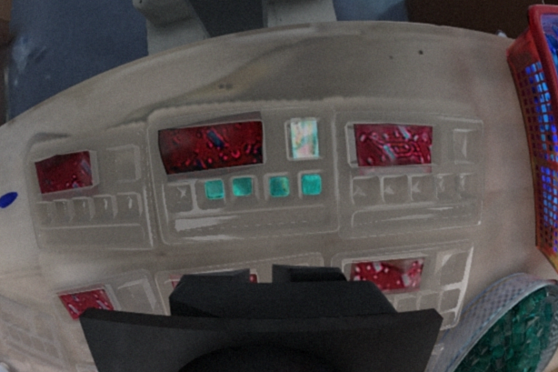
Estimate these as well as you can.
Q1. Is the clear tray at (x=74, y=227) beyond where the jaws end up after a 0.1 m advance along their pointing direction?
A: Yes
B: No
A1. B

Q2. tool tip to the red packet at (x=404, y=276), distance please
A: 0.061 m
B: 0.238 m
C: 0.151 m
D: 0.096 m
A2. C

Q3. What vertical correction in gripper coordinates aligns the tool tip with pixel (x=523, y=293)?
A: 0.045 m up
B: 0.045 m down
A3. B

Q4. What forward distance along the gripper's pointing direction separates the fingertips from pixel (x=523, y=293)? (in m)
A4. 0.017 m

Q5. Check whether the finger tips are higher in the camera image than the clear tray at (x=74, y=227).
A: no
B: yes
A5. A

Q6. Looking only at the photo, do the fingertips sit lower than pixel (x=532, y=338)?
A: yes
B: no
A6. B

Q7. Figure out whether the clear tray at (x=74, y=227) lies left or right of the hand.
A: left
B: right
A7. A

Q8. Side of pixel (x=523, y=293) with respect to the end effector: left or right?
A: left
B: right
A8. B

